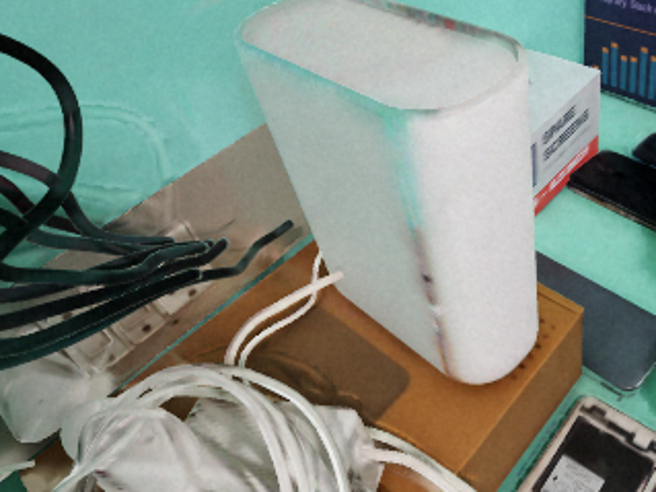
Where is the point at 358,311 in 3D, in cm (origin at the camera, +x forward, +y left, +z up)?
(43.4, -2.5, -4.7)

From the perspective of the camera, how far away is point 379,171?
26.5 centimetres

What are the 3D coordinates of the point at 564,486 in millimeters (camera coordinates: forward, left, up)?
(374, -158, -161)

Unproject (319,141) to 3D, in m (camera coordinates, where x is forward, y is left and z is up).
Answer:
(0.299, 0.002, 0.053)

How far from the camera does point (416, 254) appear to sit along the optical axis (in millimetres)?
289

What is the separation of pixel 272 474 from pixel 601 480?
0.711 ft

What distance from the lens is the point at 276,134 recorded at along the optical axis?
343 mm

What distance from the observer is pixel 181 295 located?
0.45 m

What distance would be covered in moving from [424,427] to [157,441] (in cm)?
14.7

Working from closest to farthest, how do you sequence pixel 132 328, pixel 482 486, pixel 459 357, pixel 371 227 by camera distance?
pixel 371 227, pixel 459 357, pixel 482 486, pixel 132 328

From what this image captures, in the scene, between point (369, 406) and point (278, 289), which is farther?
point (278, 289)

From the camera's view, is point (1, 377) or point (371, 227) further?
point (1, 377)

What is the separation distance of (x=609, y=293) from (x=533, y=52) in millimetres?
279

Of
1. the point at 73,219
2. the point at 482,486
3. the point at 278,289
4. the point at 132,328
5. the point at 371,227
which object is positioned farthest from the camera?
the point at 278,289

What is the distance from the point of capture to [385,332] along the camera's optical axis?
41.4 cm

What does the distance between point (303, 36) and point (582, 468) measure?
12.89 inches

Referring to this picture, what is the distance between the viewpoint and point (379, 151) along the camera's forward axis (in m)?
0.25

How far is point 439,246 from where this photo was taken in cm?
27.3

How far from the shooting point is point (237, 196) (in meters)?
0.45

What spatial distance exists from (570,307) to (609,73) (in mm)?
406

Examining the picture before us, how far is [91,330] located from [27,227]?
0.04 meters

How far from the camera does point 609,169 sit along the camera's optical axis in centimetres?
55.9
